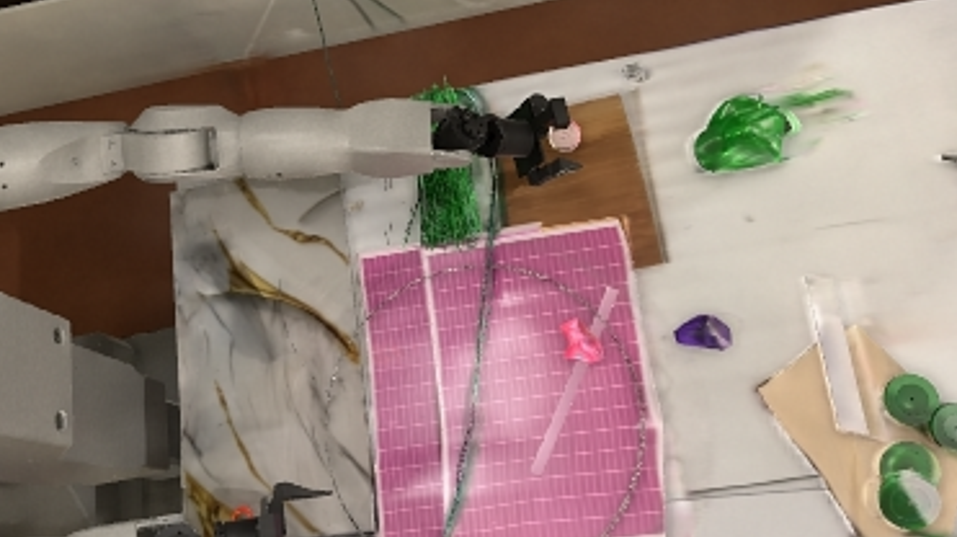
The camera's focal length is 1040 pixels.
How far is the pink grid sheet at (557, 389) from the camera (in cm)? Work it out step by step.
True size: about 32.6 cm
Edge pixels: (441, 399), (652, 381)
Size in the image = sqrt((652 - 441)^2 + (399 - 381)^2) = 212 px
Distance = focal length * true size / size in the image = 1040 * 32.6 / 212 = 159.9 cm
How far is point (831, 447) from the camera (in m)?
1.50
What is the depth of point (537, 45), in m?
2.57
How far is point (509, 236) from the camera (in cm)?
168.9
